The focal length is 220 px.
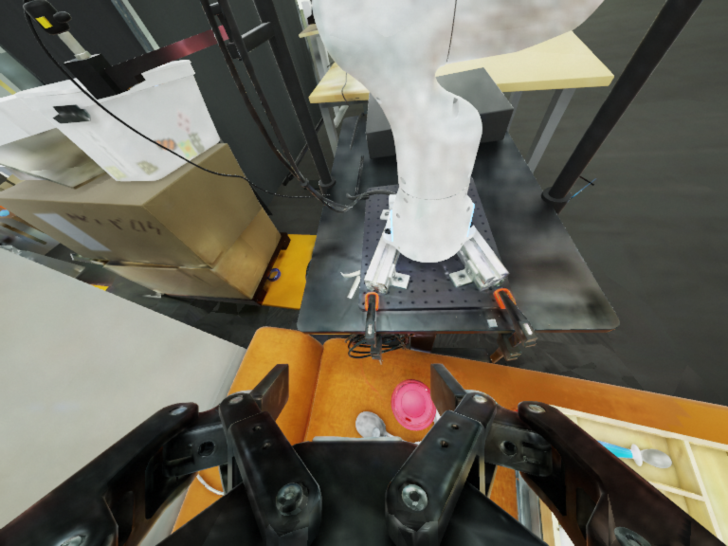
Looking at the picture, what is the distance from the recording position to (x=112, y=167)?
31.39 inches

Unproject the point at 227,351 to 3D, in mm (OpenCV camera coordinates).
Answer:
(-413, 238, 670)

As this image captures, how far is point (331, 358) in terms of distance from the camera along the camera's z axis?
2.430 ft

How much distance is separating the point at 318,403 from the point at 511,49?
80.4 cm

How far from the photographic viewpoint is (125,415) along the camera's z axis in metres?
0.437

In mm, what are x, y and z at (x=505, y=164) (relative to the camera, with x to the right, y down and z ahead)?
(417, -320, 650)

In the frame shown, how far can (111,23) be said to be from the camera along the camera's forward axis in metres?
0.958

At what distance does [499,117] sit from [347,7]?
681 millimetres

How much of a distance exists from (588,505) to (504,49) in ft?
1.030

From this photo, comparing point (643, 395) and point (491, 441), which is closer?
point (491, 441)

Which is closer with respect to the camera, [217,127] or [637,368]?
[637,368]

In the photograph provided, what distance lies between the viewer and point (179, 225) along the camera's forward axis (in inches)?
33.11

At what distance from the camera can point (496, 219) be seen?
0.546 meters

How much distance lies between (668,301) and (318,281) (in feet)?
5.302

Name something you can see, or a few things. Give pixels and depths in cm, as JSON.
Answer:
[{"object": "blue handled spoon", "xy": [652, 454], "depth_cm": 40.5}, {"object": "silver spoon", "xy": [366, 418], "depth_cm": 61.4}]

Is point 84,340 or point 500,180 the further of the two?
point 500,180

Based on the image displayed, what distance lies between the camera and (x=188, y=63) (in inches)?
32.55

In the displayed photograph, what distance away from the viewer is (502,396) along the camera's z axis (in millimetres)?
597
